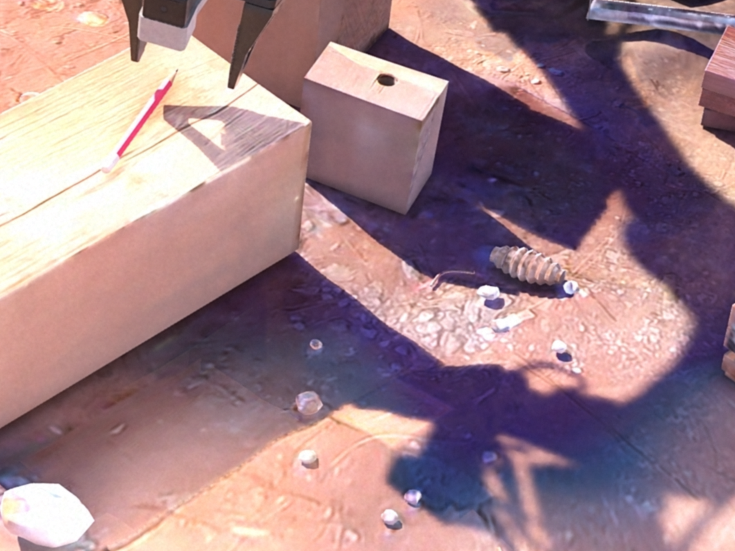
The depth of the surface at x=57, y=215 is 5 feet.
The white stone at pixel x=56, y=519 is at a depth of 5 feet.
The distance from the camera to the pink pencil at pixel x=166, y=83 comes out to 5 feet.
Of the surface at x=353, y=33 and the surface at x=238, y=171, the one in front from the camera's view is the surface at x=238, y=171.
